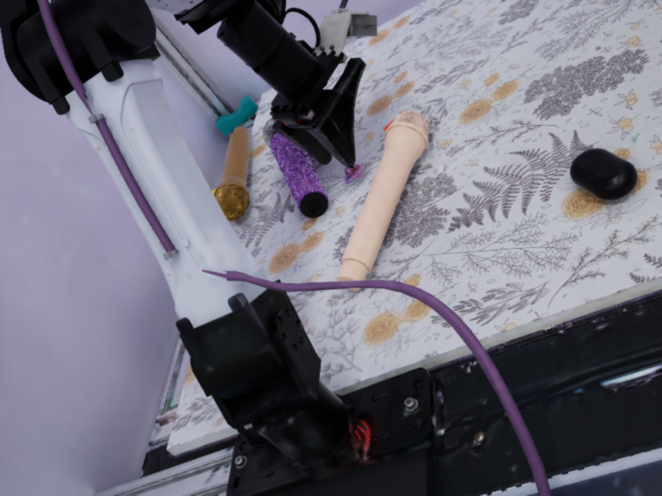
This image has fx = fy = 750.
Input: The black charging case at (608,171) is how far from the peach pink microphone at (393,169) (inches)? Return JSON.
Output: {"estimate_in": 9.7}
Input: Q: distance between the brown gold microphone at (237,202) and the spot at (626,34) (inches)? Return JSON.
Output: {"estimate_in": 20.0}
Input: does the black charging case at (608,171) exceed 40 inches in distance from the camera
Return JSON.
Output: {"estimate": false}
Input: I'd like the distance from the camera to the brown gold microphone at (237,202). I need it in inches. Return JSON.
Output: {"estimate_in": 39.2}
